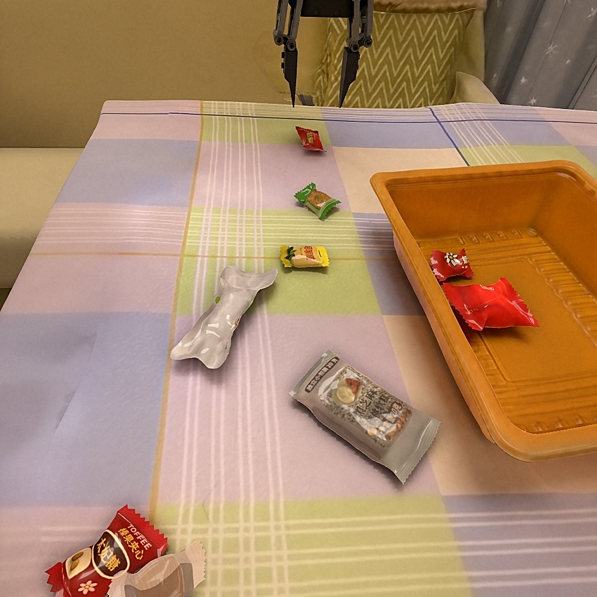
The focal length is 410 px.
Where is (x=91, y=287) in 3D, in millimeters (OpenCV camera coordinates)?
(-169, -9, 332)

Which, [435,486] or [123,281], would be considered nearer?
[435,486]

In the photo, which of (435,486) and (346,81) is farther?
(346,81)

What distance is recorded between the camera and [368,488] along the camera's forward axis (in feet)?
0.782

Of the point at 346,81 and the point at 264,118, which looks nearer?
the point at 346,81

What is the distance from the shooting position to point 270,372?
11.38 inches

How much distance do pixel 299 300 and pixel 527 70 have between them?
3.737 ft

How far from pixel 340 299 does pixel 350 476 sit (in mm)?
144

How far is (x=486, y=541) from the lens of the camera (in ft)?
0.731

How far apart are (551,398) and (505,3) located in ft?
4.306

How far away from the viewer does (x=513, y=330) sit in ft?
1.065

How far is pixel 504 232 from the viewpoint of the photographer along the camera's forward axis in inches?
15.97

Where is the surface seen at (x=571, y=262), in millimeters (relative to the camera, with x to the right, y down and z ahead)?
(248, -33, 370)

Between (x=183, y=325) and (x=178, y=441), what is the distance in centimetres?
9.3

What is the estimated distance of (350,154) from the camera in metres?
0.510

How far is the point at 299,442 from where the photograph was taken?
256mm

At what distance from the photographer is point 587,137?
22.64 inches
